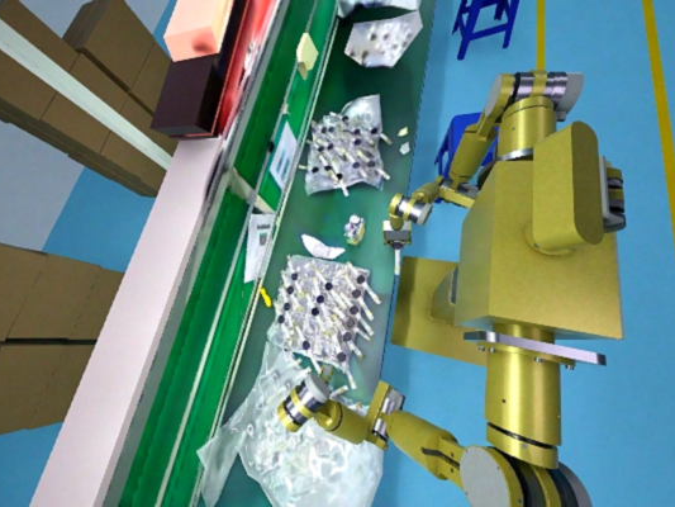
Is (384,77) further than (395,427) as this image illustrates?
Yes

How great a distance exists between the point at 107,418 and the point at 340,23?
2.181m

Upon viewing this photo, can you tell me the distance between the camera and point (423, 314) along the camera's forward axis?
4.602ft

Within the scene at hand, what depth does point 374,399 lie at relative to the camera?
0.710 metres

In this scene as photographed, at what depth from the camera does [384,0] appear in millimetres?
1549

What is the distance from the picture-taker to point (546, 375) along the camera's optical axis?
17.47 inches

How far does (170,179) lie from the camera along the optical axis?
78.9 centimetres

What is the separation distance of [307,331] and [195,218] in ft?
2.031

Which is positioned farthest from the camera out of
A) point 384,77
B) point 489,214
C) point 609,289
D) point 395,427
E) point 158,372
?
point 384,77

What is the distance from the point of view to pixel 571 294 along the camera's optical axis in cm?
42.8

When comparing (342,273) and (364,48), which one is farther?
(364,48)

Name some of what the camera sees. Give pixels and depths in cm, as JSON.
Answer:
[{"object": "dark rectangular block", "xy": [193, 93], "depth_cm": 72.4}, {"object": "white paper sheet", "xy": [255, 226], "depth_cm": 104.1}, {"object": "pale pink block", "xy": [194, 29], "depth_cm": 70.6}, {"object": "silvery sheet", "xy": [321, 350], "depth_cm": 101.3}]

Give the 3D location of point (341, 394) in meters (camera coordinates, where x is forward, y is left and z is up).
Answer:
(0.964, -0.007, -0.536)

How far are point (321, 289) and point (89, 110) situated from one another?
3.085 feet

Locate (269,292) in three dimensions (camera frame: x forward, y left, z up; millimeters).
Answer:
(1157, 328, -182)

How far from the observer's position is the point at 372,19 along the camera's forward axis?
1560 mm

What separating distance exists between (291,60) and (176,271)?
1.134m

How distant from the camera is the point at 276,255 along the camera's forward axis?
1208mm
